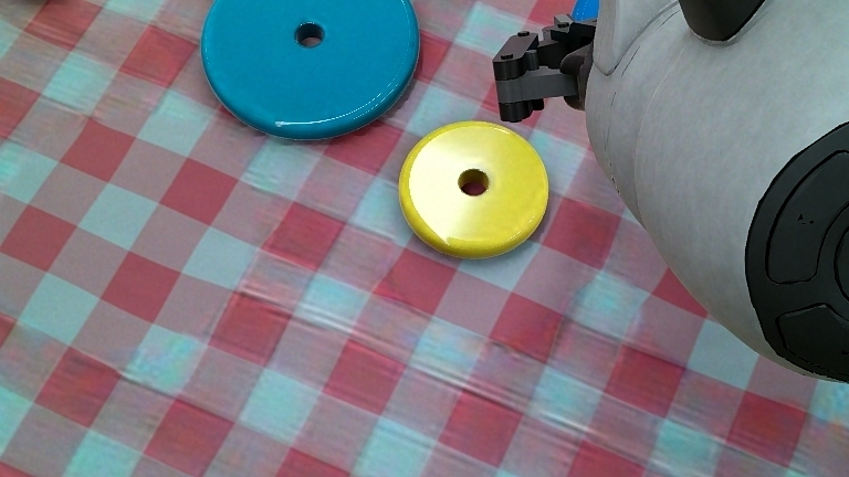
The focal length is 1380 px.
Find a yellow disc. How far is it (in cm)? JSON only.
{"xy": [481, 162], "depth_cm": 70.2}
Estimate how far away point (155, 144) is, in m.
0.728
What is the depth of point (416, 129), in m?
0.728
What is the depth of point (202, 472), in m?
0.647
